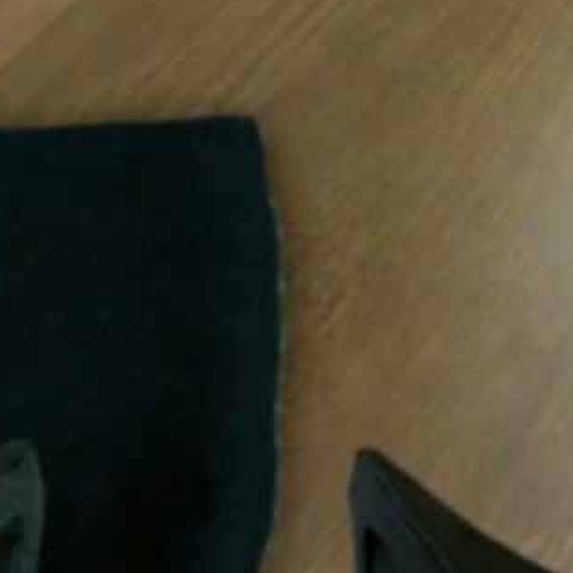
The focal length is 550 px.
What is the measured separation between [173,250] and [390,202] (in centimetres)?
6.7

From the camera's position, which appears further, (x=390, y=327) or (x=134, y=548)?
(x=390, y=327)

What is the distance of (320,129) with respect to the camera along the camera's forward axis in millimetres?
173

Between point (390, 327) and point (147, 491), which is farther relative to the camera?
point (390, 327)

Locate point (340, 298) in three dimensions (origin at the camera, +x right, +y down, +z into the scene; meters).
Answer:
(0.016, 0.004, 0.159)

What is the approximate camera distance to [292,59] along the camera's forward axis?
0.180m

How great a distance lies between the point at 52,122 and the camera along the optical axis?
18.0 centimetres

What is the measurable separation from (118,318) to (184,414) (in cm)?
3.3

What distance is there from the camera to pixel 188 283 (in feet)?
0.472

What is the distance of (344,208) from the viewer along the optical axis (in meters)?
0.166

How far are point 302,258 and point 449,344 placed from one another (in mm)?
50

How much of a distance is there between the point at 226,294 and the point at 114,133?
0.066m

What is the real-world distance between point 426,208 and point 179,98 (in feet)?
0.300

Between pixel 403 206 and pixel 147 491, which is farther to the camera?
pixel 403 206

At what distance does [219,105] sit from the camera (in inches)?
6.97

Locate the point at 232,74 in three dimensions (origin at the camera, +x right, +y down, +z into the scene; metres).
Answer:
(-0.018, -0.073, 0.180)

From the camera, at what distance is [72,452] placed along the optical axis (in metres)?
0.141

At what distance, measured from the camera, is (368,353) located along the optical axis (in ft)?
0.509

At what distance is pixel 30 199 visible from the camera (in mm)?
158

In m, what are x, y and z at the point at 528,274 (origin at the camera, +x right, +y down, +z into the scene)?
(0.074, -0.002, 0.158)

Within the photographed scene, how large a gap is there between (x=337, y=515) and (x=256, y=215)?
8.7 centimetres
